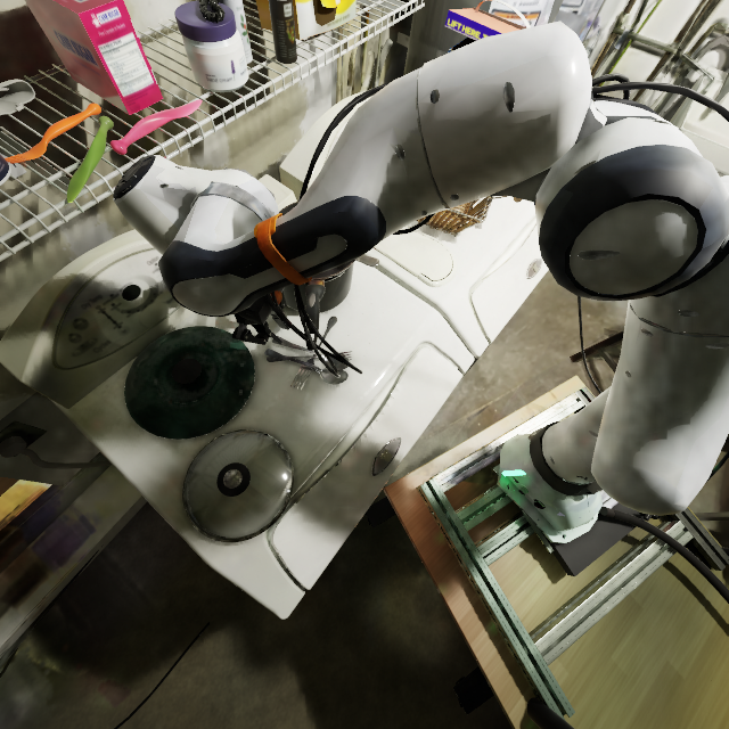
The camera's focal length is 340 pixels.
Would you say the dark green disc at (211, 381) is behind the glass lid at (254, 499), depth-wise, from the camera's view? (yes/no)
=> yes
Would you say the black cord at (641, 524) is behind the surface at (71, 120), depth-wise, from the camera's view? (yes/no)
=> yes
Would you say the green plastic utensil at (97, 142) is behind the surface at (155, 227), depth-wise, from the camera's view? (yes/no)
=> yes
